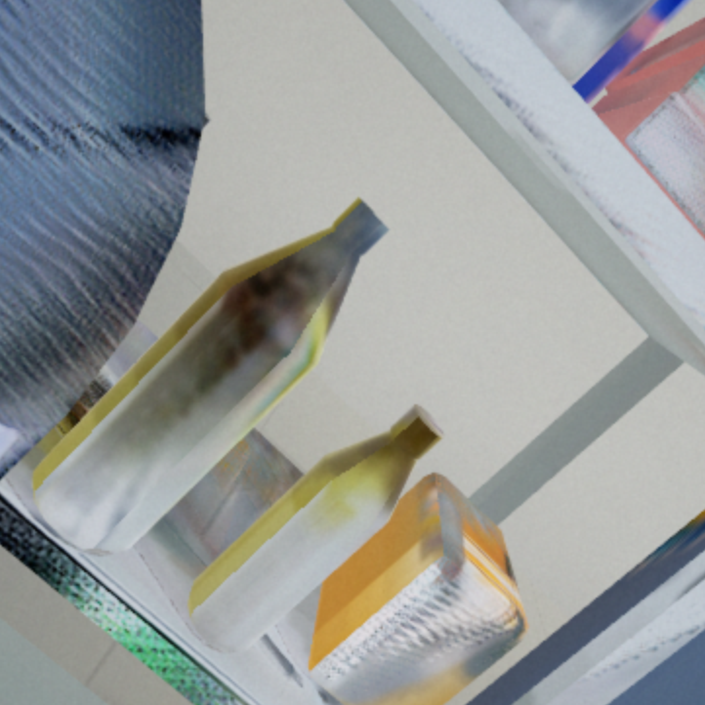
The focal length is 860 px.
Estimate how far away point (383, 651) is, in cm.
60.0
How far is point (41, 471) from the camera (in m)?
0.514
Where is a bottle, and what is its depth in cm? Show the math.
Location: (241, 311)
Endpoints: (56, 531), (374, 212)
Apparent size = √((374 − 56)² + (531 − 212)²) = 450 px
True size ≈ 26.0 cm
Depth = focal length × true size ÷ apparent size = 860 × 26.0 ÷ 450 = 49.7 cm
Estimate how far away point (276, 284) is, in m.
0.470
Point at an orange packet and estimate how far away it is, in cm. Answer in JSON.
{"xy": [399, 604], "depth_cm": 58.8}
